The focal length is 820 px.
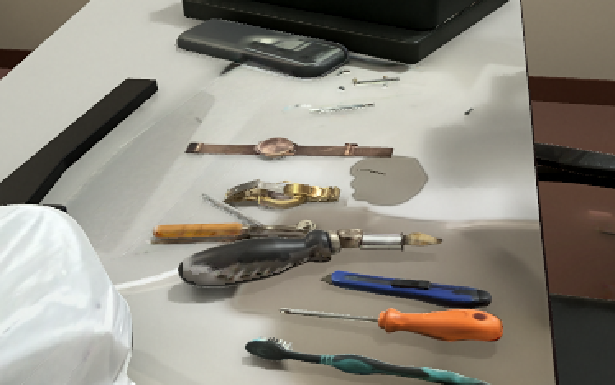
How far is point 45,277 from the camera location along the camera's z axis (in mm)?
547

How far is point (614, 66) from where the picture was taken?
255.4cm

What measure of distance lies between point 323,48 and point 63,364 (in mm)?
660

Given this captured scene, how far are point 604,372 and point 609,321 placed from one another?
0.097m

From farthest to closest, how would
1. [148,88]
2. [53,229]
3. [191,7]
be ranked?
[191,7]
[148,88]
[53,229]

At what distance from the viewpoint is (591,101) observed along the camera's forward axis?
261.6cm

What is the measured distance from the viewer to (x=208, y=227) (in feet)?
2.488

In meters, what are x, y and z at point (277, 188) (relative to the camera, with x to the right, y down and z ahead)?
(-0.030, -0.004, 0.810)

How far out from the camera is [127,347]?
1.928 ft

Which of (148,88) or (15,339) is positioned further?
(148,88)

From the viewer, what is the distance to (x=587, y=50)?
255.1cm

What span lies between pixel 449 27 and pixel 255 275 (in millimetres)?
558

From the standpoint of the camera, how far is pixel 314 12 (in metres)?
1.176

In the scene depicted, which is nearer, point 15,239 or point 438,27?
point 15,239

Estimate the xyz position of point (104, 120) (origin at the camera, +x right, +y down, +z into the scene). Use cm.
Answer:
(-23.9, -8.4, 95.7)

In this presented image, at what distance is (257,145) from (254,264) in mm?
248

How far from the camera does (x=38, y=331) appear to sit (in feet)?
1.743
